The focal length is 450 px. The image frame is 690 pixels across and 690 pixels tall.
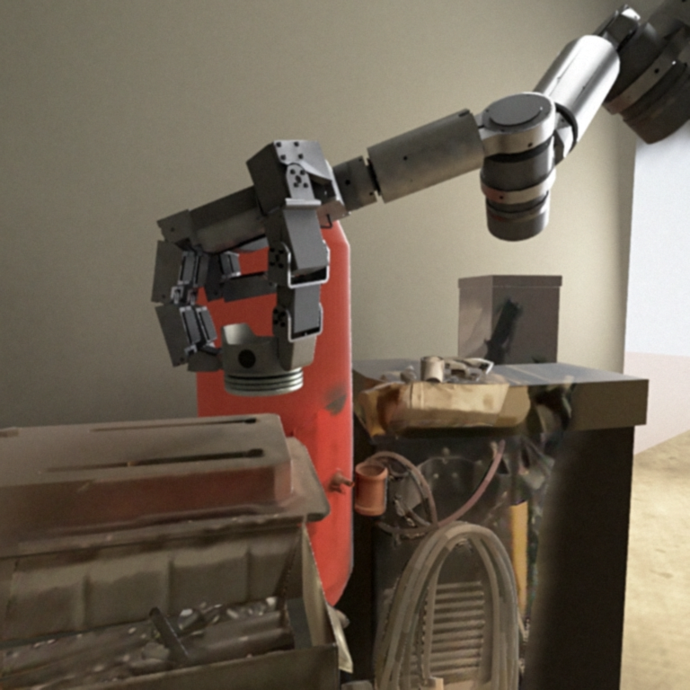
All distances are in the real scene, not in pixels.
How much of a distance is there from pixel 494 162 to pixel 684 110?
0.271m

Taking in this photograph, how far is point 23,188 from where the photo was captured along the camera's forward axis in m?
1.213

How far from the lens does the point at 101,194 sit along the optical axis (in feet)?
4.328

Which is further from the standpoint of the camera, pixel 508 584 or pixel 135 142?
pixel 135 142

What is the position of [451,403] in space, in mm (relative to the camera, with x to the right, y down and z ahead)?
(263, 145, 1109)

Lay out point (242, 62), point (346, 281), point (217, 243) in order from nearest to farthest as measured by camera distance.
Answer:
point (217, 243), point (346, 281), point (242, 62)

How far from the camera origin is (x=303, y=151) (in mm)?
323

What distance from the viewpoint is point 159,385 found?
145.5cm

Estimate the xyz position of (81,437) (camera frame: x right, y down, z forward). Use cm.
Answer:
(-27.1, 9.5, 46.0)

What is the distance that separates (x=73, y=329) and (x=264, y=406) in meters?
0.749

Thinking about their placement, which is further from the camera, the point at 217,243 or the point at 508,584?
the point at 508,584

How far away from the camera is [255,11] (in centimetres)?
154.7

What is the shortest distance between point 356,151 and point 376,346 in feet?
2.676

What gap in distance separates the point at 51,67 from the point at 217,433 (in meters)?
1.320

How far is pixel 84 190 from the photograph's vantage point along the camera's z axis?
4.244 feet

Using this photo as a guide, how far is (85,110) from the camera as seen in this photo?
128.1 centimetres

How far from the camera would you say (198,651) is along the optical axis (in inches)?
11.46

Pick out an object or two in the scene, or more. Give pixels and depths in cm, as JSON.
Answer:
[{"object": "brown metal box", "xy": [225, 456], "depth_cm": 40.9}, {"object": "pink hose", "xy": [463, 509], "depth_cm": 110.5}, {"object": "grey coiled cable", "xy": [407, 621], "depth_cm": 103.1}, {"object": "silver metal engine piston", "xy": [242, 360], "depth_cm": 36.7}]
